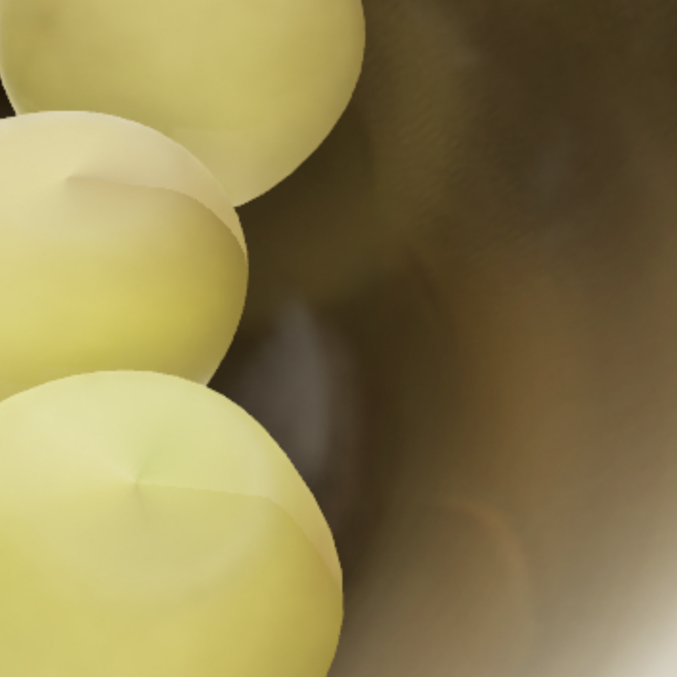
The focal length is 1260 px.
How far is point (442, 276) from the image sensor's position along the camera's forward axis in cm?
23.6

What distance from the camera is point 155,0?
19.9cm

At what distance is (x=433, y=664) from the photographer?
0.597 ft

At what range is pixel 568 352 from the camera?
21.6 centimetres

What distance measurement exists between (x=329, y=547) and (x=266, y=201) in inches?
4.19

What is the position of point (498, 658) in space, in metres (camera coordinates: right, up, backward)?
(0.022, -0.044, -0.178)

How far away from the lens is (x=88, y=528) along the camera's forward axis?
0.140 m

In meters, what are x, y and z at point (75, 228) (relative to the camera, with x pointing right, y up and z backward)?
(-0.037, 0.015, -0.174)

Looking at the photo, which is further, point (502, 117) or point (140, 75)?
point (502, 117)

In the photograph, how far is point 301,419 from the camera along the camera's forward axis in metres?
0.222

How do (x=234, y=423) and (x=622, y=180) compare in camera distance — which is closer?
(x=234, y=423)

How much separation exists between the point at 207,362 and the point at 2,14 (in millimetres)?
74

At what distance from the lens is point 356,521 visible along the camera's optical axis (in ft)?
0.686

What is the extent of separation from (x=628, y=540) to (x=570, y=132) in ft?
0.270

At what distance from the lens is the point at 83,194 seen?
0.586ft

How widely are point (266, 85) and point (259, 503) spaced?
0.084 metres

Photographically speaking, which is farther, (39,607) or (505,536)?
(505,536)

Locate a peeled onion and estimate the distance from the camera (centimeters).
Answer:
(109, 614), 13.4 centimeters
